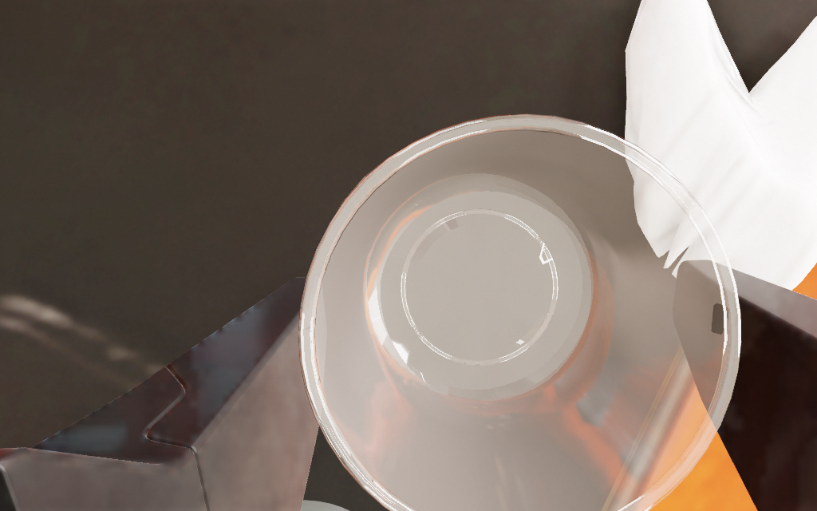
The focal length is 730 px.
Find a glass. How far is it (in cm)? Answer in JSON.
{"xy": [496, 333], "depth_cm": 13.7}
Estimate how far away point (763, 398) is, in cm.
8.8
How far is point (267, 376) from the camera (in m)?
0.08
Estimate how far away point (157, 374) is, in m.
0.08
